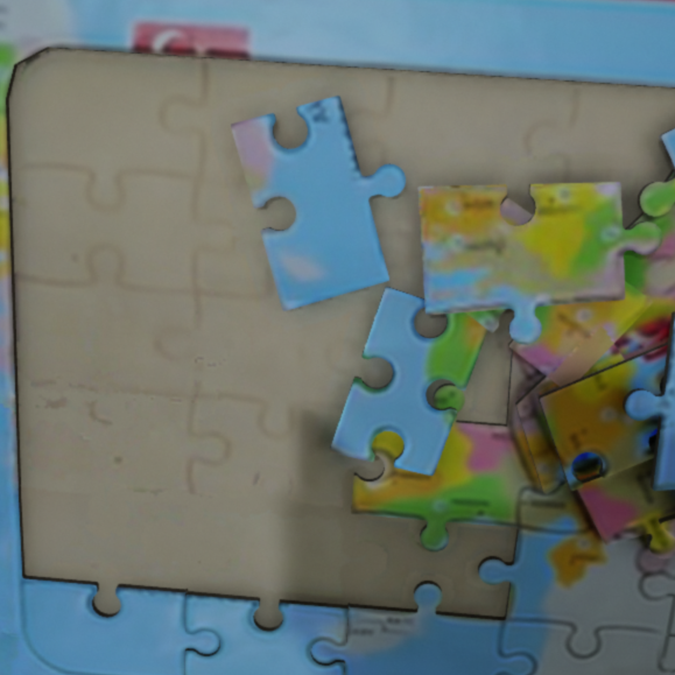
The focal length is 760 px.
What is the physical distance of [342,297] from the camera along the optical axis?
0.204m

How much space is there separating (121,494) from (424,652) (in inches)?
3.99

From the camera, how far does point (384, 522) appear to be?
0.220m

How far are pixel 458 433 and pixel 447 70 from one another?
9.6 cm

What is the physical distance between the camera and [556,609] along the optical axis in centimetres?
22.3

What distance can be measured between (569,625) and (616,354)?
8.3cm

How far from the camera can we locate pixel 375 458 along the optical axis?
21.5cm

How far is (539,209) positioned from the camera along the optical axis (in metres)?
0.192

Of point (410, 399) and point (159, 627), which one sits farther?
point (159, 627)

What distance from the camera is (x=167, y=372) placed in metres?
0.211

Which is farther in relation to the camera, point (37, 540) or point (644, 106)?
point (37, 540)

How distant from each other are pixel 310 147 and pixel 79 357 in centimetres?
8.6

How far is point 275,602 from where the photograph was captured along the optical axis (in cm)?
22.7

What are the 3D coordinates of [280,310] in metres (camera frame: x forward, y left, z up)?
(0.205, 0.015, 0.007)

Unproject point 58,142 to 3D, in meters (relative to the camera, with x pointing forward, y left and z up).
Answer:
(0.196, 0.073, 0.051)

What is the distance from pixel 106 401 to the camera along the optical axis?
0.700 ft

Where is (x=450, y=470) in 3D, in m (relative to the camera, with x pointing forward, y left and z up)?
(0.213, -0.032, -0.037)

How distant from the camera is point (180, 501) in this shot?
0.722 ft

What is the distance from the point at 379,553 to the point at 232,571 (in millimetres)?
44

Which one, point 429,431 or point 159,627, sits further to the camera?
point 159,627

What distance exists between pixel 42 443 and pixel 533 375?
13.9 cm
